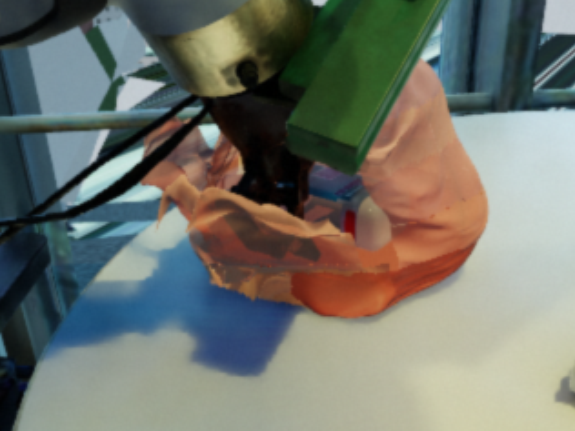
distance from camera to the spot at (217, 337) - 42.9 centimeters
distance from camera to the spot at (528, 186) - 62.6 centimeters
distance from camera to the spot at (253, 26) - 34.2 centimeters
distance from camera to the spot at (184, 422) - 35.9 centimeters
